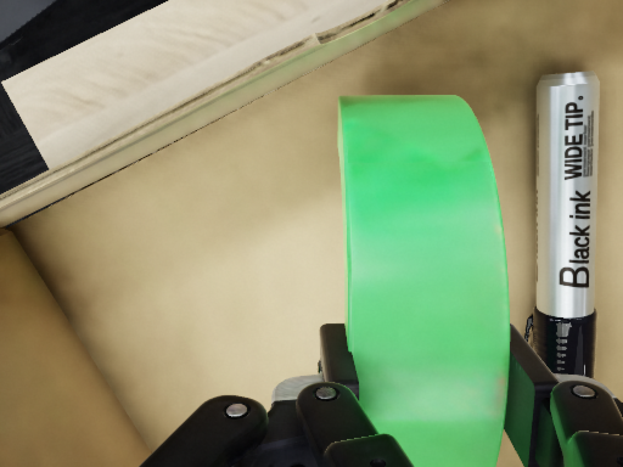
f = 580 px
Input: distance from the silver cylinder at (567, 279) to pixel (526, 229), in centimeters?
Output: 2.7
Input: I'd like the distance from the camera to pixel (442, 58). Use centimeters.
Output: 21.8
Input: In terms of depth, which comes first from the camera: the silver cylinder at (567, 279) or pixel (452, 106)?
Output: pixel (452, 106)
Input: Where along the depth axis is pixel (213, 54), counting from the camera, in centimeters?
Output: 22.1
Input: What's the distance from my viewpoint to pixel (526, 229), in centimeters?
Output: 23.4
